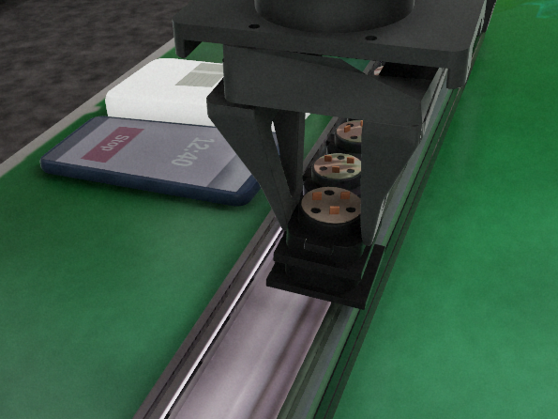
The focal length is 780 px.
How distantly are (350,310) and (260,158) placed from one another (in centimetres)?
9.7

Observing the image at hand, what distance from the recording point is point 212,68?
2.012 feet

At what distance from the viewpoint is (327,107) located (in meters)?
0.264

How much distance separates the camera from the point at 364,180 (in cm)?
28.6

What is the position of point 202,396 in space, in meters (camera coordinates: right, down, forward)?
(-0.033, 0.080, 0.333)

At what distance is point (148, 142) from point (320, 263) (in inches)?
10.34

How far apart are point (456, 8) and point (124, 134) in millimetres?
341

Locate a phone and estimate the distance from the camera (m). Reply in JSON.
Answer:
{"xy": [143, 163], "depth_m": 0.525}

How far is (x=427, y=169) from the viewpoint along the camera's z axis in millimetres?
503

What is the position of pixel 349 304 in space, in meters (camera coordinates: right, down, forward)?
(0.030, 0.040, 0.329)

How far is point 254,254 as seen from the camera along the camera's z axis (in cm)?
39.2

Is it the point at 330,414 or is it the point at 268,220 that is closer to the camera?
the point at 330,414

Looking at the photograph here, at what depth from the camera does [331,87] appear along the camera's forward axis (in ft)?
0.858

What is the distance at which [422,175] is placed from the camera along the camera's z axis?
1.601ft

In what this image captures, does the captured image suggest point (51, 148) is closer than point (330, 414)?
No

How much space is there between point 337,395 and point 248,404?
4.6 cm

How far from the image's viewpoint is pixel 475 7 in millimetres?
269

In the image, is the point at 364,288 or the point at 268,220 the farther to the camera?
the point at 268,220
